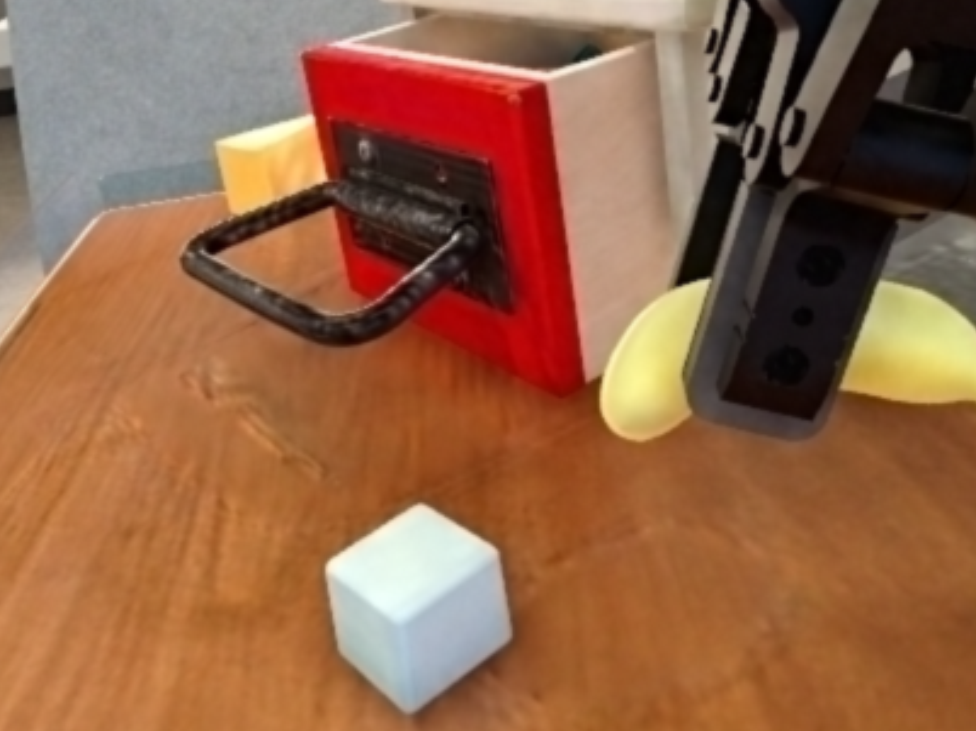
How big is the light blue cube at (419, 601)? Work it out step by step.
True size: about 3.1 cm
Opposite edges: (369, 535), (470, 669)
Apparent size = sqrt((470 - 369)^2 + (669 - 535)^2) = 168 px
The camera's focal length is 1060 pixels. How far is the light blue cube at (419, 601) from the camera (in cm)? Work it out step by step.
Distance from the camera = focal length * true size / apparent size = 1060 * 3.1 / 168 = 19.6 cm
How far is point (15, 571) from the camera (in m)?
0.251
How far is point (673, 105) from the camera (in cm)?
27.5
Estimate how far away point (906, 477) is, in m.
0.233
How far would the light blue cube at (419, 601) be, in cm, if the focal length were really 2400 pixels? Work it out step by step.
Distance from the camera = focal length * true size / apparent size = 2400 * 3.1 / 168 = 44.3 cm
